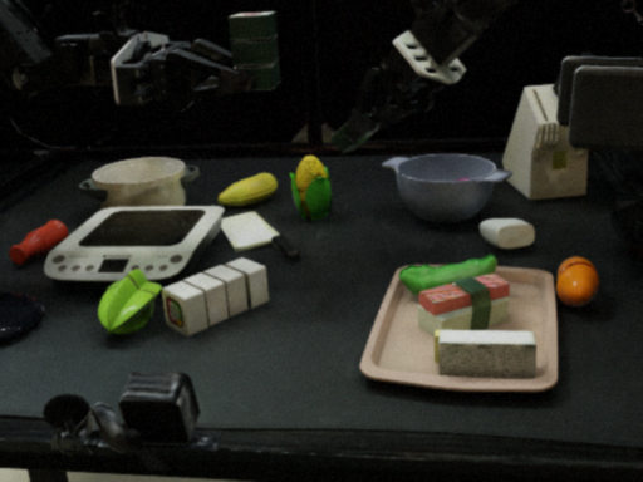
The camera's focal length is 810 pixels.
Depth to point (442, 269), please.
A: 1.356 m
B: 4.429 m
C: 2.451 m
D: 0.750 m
D
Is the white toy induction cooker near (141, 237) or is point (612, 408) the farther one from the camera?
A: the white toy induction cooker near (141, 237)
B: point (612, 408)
A
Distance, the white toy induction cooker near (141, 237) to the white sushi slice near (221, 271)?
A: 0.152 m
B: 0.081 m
A
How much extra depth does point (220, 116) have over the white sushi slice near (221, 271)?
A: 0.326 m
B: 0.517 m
B
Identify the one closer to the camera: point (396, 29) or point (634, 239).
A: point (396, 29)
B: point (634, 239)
B
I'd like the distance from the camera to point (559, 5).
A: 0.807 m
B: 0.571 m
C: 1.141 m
C
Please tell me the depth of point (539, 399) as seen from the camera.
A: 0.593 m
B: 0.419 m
A
